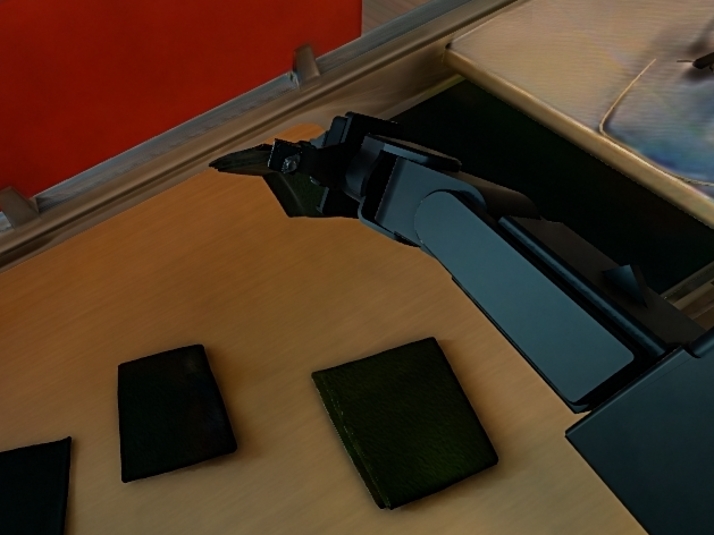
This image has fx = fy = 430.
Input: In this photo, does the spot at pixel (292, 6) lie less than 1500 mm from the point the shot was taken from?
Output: Yes
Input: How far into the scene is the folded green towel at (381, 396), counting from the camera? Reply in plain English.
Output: The folded green towel at (381, 396) sits about 567 mm away.
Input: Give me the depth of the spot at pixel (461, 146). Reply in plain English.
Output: The depth is 954 mm.
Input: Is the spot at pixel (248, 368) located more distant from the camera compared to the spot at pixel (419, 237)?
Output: Yes
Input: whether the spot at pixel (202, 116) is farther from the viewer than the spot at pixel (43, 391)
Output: Yes
